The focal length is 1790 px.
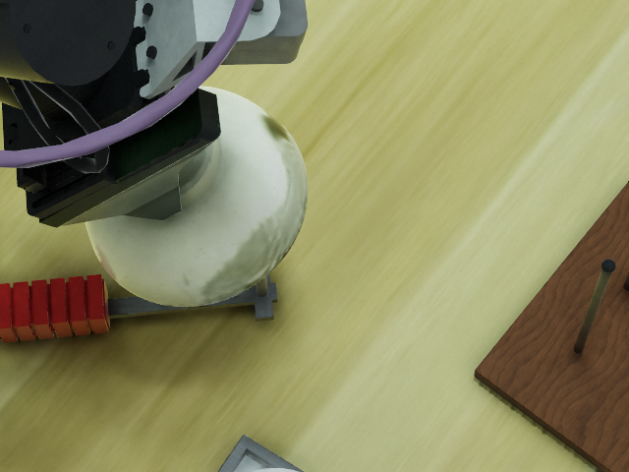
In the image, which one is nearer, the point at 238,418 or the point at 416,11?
the point at 238,418

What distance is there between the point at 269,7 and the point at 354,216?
323 mm

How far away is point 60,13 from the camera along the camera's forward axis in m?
0.626

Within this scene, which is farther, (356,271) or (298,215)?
(356,271)

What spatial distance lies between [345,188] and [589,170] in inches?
5.49

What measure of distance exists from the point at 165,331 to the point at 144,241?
139 mm

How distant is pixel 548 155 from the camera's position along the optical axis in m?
1.023

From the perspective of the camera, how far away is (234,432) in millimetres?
959

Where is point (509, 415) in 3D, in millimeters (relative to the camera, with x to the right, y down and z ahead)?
(105, 96, 961)

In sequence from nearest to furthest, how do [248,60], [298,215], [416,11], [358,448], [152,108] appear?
[152,108] < [248,60] < [298,215] < [358,448] < [416,11]

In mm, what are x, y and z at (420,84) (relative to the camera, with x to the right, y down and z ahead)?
(62, -89, 1042)

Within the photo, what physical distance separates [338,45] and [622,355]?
249 millimetres

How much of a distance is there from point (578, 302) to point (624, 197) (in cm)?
7.0

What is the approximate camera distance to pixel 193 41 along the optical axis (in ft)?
2.263

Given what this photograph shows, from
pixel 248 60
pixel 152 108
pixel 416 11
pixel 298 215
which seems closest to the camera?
pixel 152 108

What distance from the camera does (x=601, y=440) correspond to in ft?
3.098

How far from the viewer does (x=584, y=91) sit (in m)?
1.039

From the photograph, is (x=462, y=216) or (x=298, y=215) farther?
(x=462, y=216)

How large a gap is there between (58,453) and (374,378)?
17.5 centimetres

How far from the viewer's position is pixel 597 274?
98.2cm

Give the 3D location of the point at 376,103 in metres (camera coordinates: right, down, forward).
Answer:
(0.036, -0.077, 1.038)

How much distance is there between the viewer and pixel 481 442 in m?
0.955

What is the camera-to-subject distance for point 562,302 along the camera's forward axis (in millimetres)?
976
